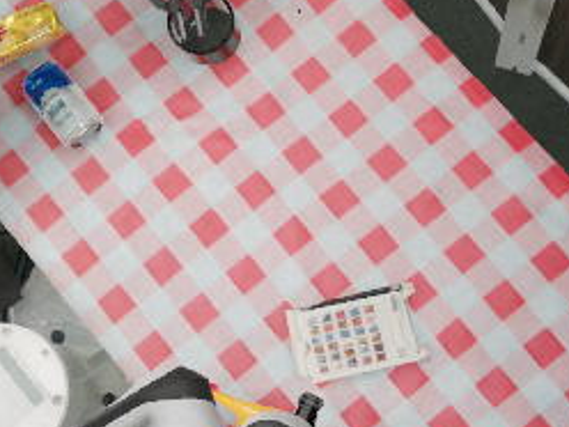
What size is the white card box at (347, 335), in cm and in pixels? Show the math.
True size ≈ 16.1 cm
Edges: (294, 348), (412, 320)
Size in pixels = √((412 − 294)² + (348 − 320)²) = 121 px
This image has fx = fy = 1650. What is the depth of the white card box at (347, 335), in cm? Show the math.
Distance = focal length × true size ÷ size in pixels = 1650 × 16.1 ÷ 121 = 219.5 cm
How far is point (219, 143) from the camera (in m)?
2.26
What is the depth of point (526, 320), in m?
2.17
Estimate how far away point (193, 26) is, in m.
2.14
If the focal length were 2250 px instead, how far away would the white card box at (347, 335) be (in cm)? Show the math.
Distance = focal length × true size ÷ size in pixels = 2250 × 16.1 ÷ 121 = 299.4 cm
